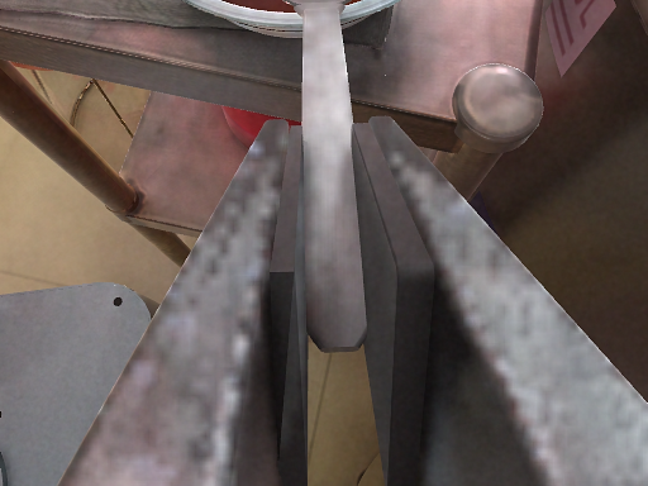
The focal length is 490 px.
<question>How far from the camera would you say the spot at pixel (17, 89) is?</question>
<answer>37.7 centimeters</answer>
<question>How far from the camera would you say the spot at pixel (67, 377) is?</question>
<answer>64.6 centimeters</answer>
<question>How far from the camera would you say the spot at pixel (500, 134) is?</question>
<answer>25.5 centimeters</answer>
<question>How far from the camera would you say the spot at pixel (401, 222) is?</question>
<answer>4.8 centimeters</answer>
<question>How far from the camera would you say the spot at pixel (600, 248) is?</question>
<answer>32.5 centimeters</answer>
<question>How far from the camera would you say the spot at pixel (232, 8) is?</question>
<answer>21.4 centimeters</answer>
